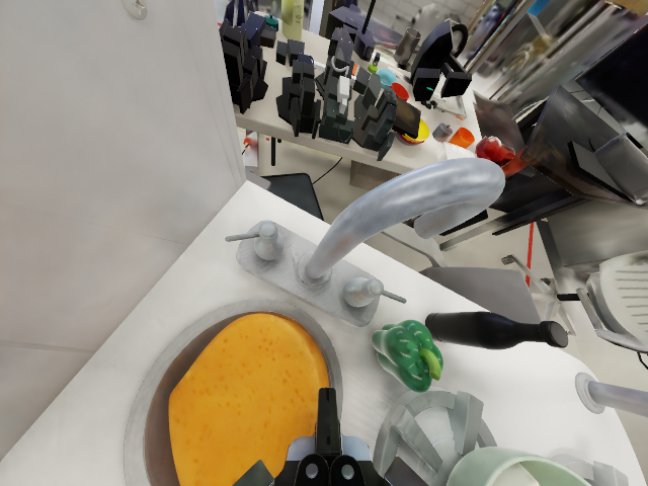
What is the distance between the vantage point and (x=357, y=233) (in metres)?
0.091

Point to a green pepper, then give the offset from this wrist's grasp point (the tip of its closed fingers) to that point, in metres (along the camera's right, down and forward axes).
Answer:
(406, 339), offset (0.065, -0.019, 0.040)

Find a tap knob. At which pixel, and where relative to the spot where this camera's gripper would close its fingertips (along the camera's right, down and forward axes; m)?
(352,292), offset (0.024, -0.052, 0.060)

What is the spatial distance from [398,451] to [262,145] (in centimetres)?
152.6

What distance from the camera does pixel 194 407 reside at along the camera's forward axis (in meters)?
0.146

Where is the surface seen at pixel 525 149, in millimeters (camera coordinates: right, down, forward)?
(788, -366, 746)

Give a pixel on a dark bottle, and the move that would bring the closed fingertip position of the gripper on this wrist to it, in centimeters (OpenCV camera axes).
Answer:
(487, 335), offset (13.4, -2.0, 4.4)

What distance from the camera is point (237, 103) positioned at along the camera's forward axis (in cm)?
60.3

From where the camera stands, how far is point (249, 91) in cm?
56.6

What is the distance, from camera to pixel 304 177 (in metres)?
1.159

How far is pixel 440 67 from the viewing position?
2.694 ft

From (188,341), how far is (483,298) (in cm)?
58.6

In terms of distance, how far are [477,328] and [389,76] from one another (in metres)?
1.095

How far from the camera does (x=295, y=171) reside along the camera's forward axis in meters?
1.322

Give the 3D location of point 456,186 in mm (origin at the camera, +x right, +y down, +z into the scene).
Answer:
(51, -22, 74)

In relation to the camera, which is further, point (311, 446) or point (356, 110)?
point (356, 110)

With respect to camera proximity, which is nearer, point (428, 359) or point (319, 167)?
point (428, 359)

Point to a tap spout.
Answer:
(439, 194)

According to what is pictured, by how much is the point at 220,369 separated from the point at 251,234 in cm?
11.4

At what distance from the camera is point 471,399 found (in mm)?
180

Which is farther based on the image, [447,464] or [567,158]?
[567,158]
